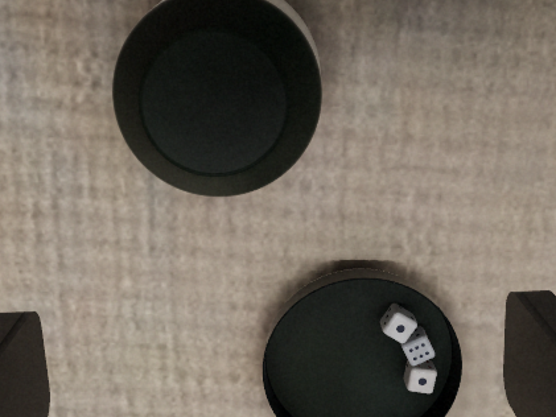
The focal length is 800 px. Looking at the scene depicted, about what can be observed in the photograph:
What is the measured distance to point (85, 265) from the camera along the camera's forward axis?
33.7 centimetres

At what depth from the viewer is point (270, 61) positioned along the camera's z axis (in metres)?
0.248

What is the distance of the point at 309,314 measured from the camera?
341 millimetres

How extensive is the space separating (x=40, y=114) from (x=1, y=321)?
0.640ft

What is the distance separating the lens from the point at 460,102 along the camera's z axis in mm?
320

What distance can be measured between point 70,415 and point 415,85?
0.207m

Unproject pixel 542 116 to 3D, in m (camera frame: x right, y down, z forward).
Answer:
(0.106, -0.037, 0.322)

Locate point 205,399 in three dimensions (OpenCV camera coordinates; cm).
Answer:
(-3.2, 8.5, 35.5)

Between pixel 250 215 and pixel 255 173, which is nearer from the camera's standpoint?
pixel 255 173

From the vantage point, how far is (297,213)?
0.332 meters

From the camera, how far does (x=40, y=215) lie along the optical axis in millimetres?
330

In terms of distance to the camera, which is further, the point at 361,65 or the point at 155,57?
the point at 361,65

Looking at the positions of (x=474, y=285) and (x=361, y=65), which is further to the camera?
(x=474, y=285)

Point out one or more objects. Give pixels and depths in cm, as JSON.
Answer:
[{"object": "black dice cup", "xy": [234, 123], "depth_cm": 25.3}]

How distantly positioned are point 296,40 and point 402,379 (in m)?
0.165

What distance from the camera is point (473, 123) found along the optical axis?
322 mm

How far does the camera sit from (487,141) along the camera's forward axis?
1.065 feet

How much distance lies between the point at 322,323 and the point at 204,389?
6.1 cm
